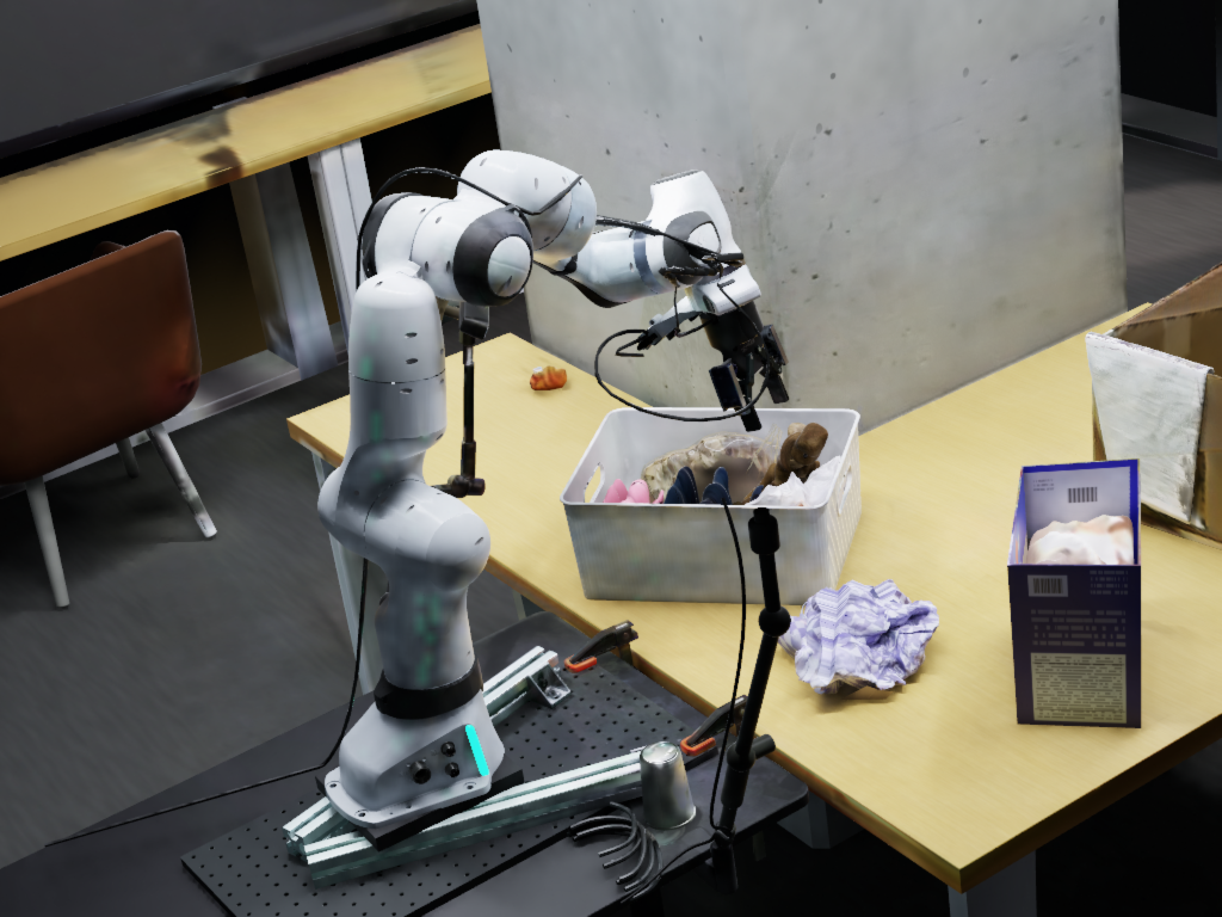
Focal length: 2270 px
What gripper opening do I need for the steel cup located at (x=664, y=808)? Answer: 0.06 meters.
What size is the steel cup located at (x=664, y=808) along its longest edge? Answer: 0.11 meters.
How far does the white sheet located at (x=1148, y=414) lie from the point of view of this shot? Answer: 3.11 meters.
